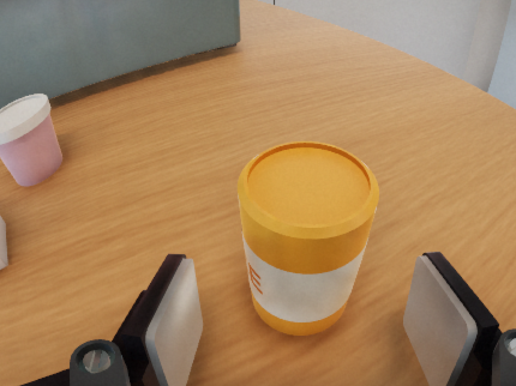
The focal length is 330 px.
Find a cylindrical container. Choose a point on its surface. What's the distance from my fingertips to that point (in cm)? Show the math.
Where the fingertips would meet: at (304, 283), depth: about 10.8 cm
Cylindrical container: at (301, 267), depth: about 8.9 cm
Forward = object depth - fingertip depth = 8.9 - 10.8 = -1.9 cm
Right of the fingertips: about -0.2 cm
Down from the fingertips: about -1.1 cm
Straight-line distance = sqrt(forward^2 + right^2 + down^2) = sqrt((-1.9)^2 + (-0.2)^2 + (-1.1)^2) = 2.2 cm
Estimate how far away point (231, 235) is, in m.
0.166
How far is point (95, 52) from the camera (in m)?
0.273
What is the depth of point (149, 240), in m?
0.161
